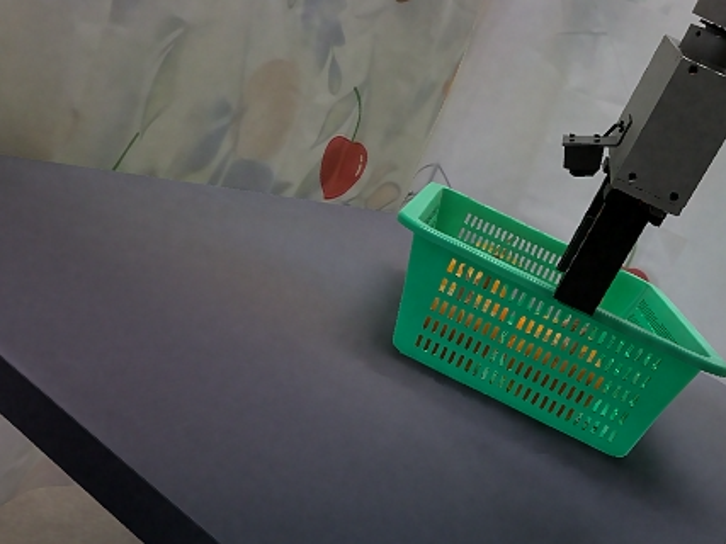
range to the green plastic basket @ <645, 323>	869 millimeters
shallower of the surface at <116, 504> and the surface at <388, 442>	the surface at <116, 504>
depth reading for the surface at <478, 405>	678 millimeters
